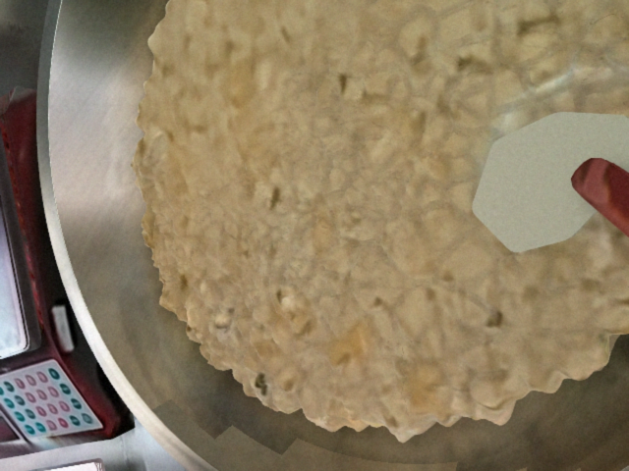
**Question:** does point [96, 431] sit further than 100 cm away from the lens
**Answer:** No.

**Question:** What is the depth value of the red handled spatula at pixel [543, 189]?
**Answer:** 28.6 cm.

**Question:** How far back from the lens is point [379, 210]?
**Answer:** 34.5 cm.

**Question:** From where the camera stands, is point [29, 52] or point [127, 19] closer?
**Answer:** Point [127, 19].

